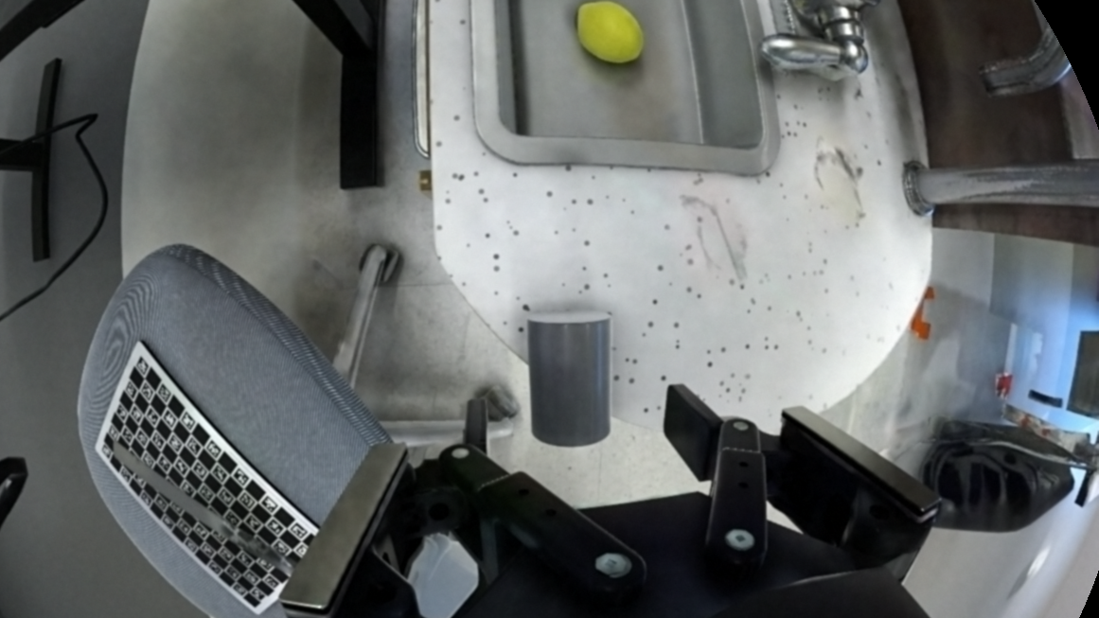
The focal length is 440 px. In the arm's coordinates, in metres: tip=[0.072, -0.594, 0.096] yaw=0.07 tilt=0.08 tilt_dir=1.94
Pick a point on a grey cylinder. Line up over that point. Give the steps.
Grey cylinder: at (571, 340)
Going straight down, the gripper lands at: (562, 378)
Gap right in the image ≈ 0.005 m
Gap up in the image ≈ 0.018 m
Image right, in the arm's axes = (cos(yaw), sin(yaw)) = (cos(0.07), sin(0.07)) = (0.998, 0.070)
Image up, in the arm's axes = (-sin(yaw), cos(yaw)) = (-0.070, 0.998)
Move = gap right * image right + gap up * image up = 0.005 * (0.998, 0.070) + 0.018 * (-0.070, 0.998) = (0.004, 0.018) m
Target = tip + move = (0.072, -0.594) + (0.004, 0.018) = (0.076, -0.576) m
Distance to move = sqrt(0.004^2 + 0.018^2) = 0.018 m
Lined up before the move (within 0.02 m)? 0.018 < 0.02, so yes
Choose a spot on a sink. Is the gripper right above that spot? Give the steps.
Sink: at (530, 107)
Going straight down, the gripper lands at: (562, 378)
Gap right in the image ≈ 0.002 m
Gap up in the image ≈ 0.160 m
Image right, in the arm's axes = (cos(yaw), sin(yaw)) = (cos(0.07), sin(0.07)) = (0.998, 0.070)
Image up, in the arm's axes = (-sin(yaw), cos(yaw)) = (-0.070, 0.998)
Move = gap right * image right + gap up * image up = 0.002 * (0.998, 0.070) + 0.160 * (-0.070, 0.998) = (-0.009, 0.160) m
Target = tip + move = (0.072, -0.594) + (-0.009, 0.160) = (0.063, -0.434) m
Distance to move = sqrt((-0.009)^2 + 0.160^2) = 0.160 m
Lined up (within 0.02 m)? 0.160 >= 0.02, so no
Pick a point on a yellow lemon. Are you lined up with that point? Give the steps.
Yellow lemon: at (611, 33)
Going straight down, the gripper lands at: (562, 378)
Gap right in the image ≈ 0.055 m
Gap up in the image ≈ 0.203 m
Image right, in the arm's axes = (cos(yaw), sin(yaw)) = (cos(0.07), sin(0.07)) = (0.998, 0.070)
Image up, in the arm's axes = (-sin(yaw), cos(yaw)) = (-0.070, 0.998)
Move = gap right * image right + gap up * image up = 0.055 * (0.998, 0.070) + 0.203 * (-0.070, 0.998) = (0.041, 0.206) m
Target = tip + move = (0.072, -0.594) + (0.041, 0.206) = (0.113, -0.388) m
Distance to move = sqrt(0.041^2 + 0.206^2) = 0.210 m
Lined up (within 0.02 m)? 0.210 >= 0.02, so no
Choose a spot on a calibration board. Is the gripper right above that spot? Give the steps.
Calibration board: at (191, 457)
Going straight down, the gripper lands at: (562, 378)
Gap right in the image ≈ -0.359 m
Gap up in the image ≈ -0.116 m
Image right, in the arm's axes = (cos(yaw), sin(yaw)) = (cos(0.07), sin(0.07)) = (0.998, 0.070)
Image up, in the arm's axes = (-sin(yaw), cos(yaw)) = (-0.070, 0.998)
Move = gap right * image right + gap up * image up = -0.359 * (0.998, 0.070) + (-0.116) * (-0.070, 0.998) = (-0.350, -0.141) m
Target = tip + move = (0.072, -0.594) + (-0.350, -0.141) = (-0.278, -0.735) m
Distance to move = sqrt((-0.350)^2 + (-0.141)^2) = 0.377 m
Lined up (within 0.02 m)? 0.377 >= 0.02, so no
